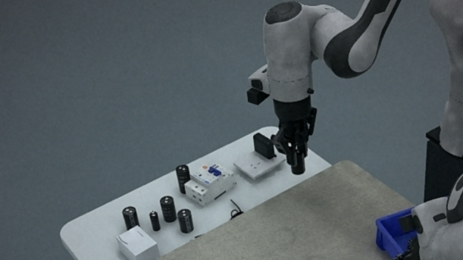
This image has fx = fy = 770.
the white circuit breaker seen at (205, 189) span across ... 0.08 metres
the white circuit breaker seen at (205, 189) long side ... 0.11 metres
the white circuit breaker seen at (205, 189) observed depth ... 1.73 metres
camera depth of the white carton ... 1.59 metres
